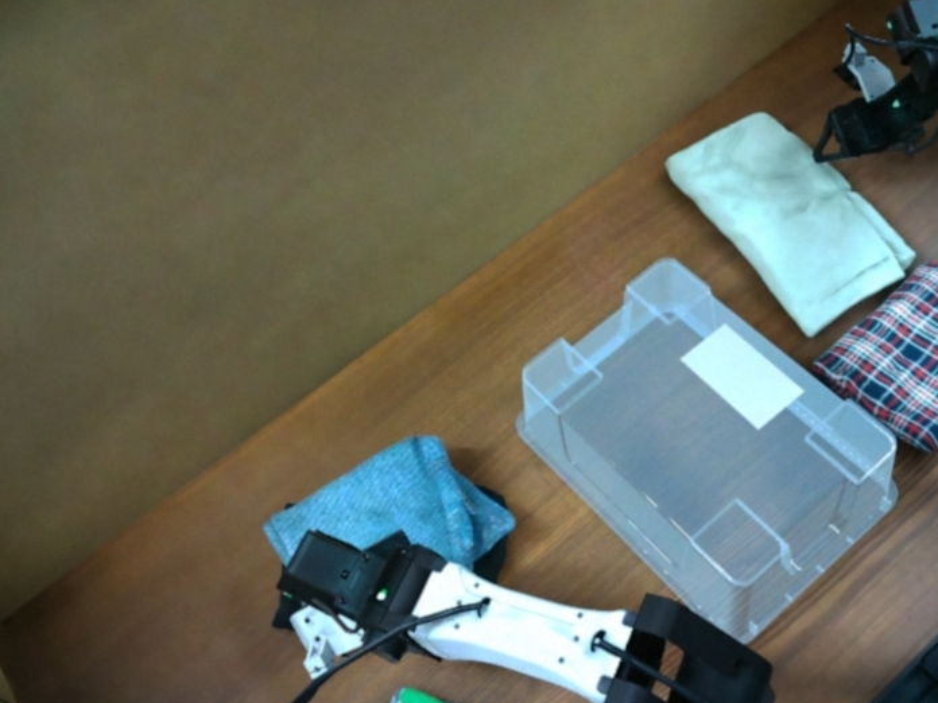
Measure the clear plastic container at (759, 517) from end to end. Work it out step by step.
Physical size ~ 37.5 cm
Edge pixels: (598, 326), (832, 562)
Size in pixels = sqrt((832 - 598)**2 + (562 - 326)**2) = 332 px
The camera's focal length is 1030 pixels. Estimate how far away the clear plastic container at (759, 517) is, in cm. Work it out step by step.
Depth = focal length * physical size / size in pixels = 1030 * 37.5 / 332 = 116.3 cm
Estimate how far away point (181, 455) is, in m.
1.280
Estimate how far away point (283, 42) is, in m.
0.991
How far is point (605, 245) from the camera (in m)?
1.433
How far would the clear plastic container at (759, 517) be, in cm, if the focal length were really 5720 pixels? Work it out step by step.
Depth = focal length * physical size / size in pixels = 5720 * 37.5 / 332 = 646.1 cm
